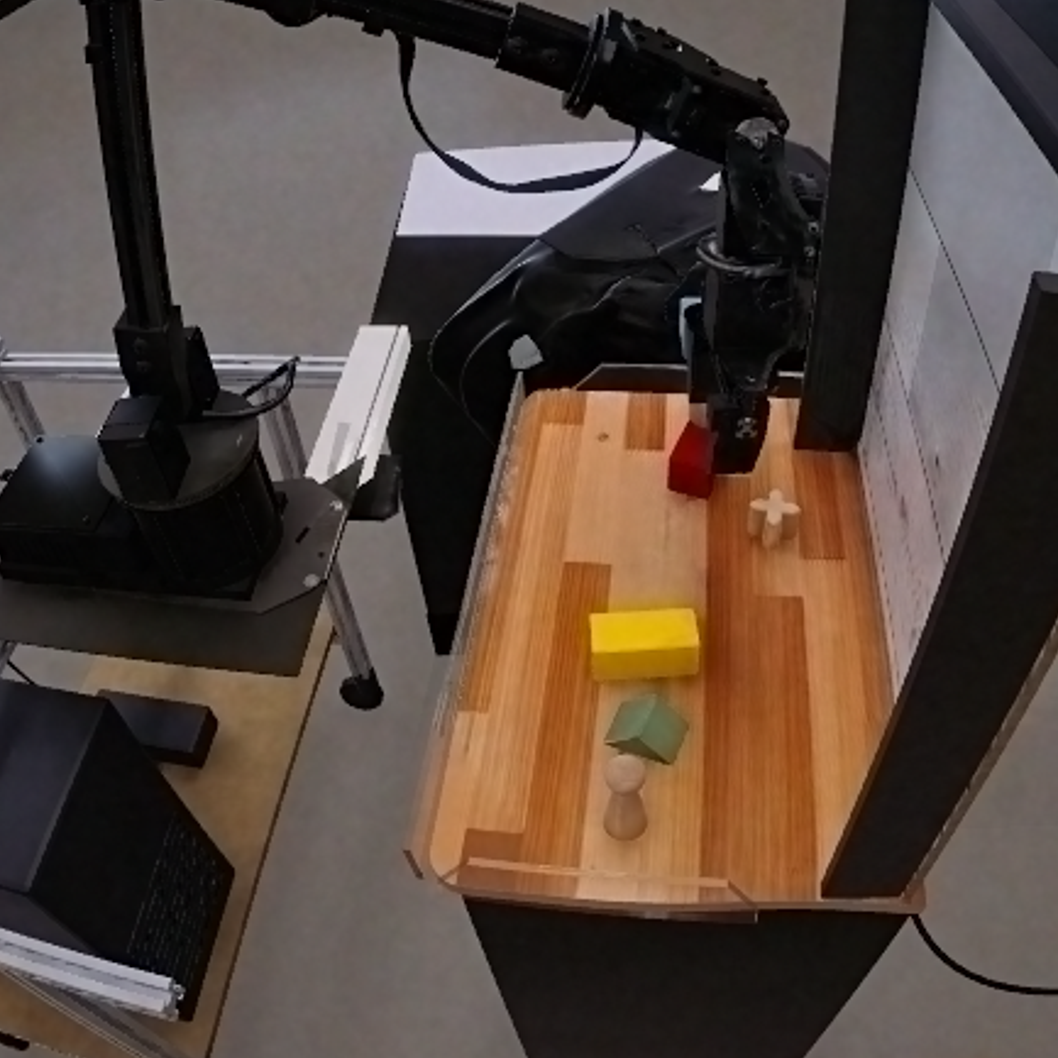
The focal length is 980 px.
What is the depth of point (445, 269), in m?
0.99
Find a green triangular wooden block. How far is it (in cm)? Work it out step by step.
Position in the image: (631, 729)
Opposite edges: (616, 714), (683, 737)
Apparent size = sqrt((683 - 616)^2 + (737 - 714)^2) = 71 px
Actual size: about 3.9 cm
Distance = focal length * actual size / apparent size = 980 * 3.9 / 71 = 53.8 cm
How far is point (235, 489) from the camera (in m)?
0.54
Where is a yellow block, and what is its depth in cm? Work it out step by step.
Position in the image: (678, 651)
Opposite edges: (591, 647), (698, 641)
Apparent size = sqrt((698 - 591)^2 + (647 - 641)^2) = 107 px
Actual size: about 6.0 cm
Distance = focal length * actual size / apparent size = 980 * 6.0 / 107 = 55.0 cm
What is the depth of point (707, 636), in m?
0.57
